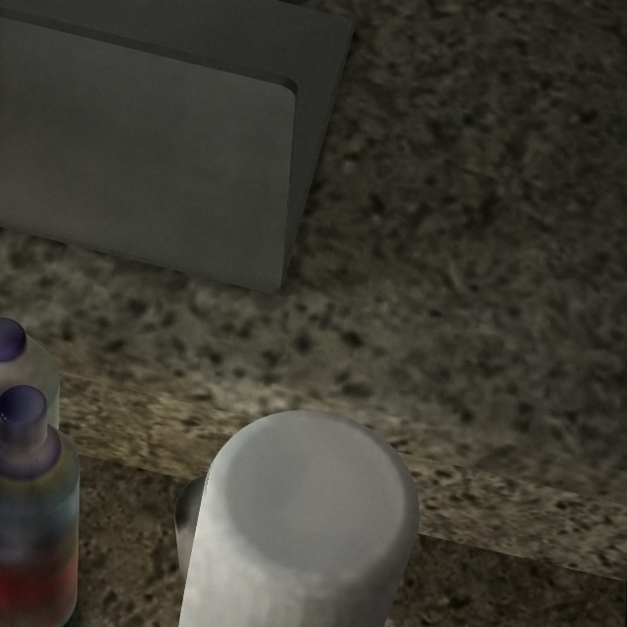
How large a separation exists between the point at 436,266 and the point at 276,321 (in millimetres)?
102

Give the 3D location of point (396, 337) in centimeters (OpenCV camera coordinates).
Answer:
(4.5, 1.3, 91.3)

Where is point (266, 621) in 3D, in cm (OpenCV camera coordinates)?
(-1.8, 12.1, 65.6)

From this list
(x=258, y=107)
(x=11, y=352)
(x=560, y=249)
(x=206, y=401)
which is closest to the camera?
(x=258, y=107)

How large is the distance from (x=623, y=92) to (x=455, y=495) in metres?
0.289

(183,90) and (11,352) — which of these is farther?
(11,352)

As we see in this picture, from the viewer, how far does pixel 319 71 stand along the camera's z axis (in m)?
1.012

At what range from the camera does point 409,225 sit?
37.88 inches

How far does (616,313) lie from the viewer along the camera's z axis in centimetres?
94.4

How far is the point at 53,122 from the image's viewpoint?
31.44 inches

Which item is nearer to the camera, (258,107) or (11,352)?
(258,107)

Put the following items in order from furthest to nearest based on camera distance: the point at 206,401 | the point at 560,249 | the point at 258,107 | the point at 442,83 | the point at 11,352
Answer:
the point at 442,83 > the point at 560,249 > the point at 206,401 > the point at 11,352 > the point at 258,107

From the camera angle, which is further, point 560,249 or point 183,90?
point 560,249

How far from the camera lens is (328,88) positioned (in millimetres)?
1004

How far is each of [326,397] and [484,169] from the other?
195 millimetres

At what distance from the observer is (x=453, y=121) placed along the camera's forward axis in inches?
40.02

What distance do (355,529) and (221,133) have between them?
215 mm

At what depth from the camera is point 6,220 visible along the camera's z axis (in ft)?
2.976

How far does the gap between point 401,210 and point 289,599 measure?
1.236 feet

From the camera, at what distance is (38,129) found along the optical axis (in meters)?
0.808

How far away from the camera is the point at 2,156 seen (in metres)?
0.841

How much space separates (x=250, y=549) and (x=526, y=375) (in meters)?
0.310

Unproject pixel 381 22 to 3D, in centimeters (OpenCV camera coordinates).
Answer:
(4.3, -18.5, 106.1)
